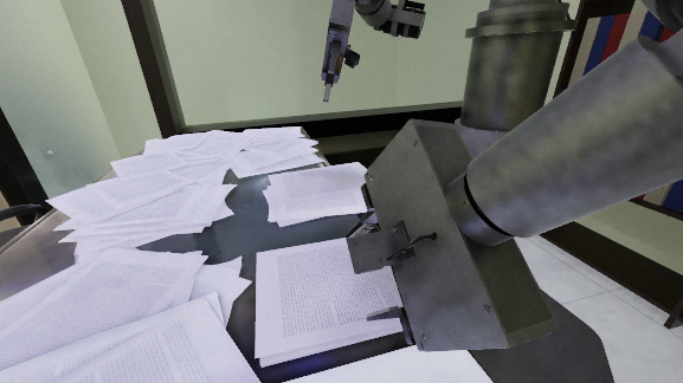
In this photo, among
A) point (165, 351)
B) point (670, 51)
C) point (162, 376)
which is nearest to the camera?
point (670, 51)

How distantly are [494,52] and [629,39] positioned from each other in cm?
124.9

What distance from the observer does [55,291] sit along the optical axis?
17.01 inches

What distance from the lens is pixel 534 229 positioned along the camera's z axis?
0.143m

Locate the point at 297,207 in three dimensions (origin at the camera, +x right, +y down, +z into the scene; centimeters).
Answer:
(-10.7, 3.9, 67.1)

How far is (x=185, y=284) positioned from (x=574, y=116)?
1.657ft

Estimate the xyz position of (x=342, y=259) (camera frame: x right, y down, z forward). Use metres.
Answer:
(0.000, 0.118, 0.488)

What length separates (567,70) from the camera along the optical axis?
148.5 centimetres

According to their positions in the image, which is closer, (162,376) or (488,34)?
(162,376)

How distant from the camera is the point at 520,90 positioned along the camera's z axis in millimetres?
503

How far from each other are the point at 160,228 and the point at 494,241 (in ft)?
2.140

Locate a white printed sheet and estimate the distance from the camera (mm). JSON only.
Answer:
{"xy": [341, 207], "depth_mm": 666}

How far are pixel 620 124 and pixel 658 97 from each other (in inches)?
0.43

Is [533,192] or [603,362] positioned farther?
[603,362]

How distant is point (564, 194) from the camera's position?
4.82 inches

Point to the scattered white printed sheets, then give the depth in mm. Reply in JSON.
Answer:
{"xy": [269, 144], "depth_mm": 1199}

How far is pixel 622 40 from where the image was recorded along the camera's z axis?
1.266 metres

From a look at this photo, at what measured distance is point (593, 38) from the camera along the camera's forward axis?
137.8 centimetres

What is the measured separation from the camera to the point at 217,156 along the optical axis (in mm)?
1059
